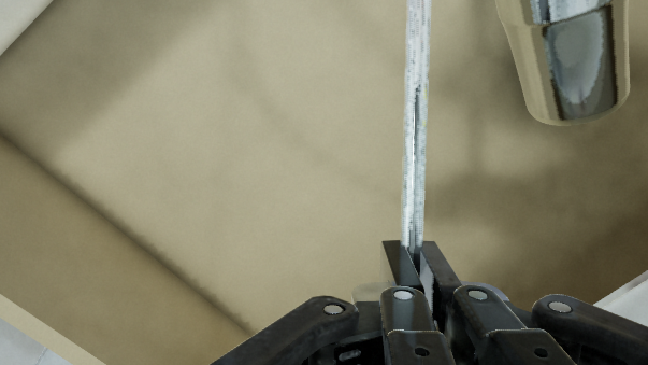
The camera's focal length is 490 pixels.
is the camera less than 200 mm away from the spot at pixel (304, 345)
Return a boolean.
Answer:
True
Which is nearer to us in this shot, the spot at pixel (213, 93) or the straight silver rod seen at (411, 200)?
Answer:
The straight silver rod seen at (411, 200) is the nearer one.
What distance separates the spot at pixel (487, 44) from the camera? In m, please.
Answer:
0.318 m or so.
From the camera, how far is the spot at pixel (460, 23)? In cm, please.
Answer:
About 31.1 cm from the camera.
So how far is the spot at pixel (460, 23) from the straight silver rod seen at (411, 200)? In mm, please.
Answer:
Roughly 200 mm.
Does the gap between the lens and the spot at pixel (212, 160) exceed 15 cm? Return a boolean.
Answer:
True
